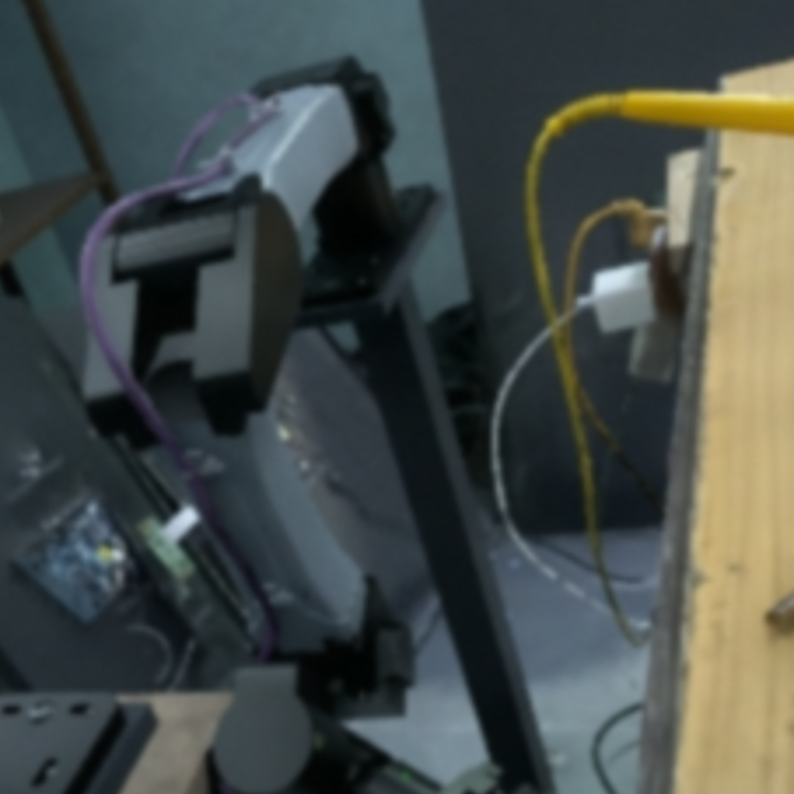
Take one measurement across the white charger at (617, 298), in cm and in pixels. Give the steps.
True span ≈ 6.4 cm
Edges: (577, 307), (646, 293)
Span in pixels = √((646 - 577)² + (307 - 293)²) = 70 px
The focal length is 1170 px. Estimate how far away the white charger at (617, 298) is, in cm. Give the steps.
Distance from the camera = focal length × true span / span in pixels = 1170 × 6.4 / 70 = 107.0 cm
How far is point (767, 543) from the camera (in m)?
0.484
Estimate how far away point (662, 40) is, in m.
1.716
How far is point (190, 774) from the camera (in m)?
1.041
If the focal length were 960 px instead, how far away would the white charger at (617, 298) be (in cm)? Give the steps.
Distance from the camera = focal length × true span / span in pixels = 960 × 6.4 / 70 = 87.8 cm
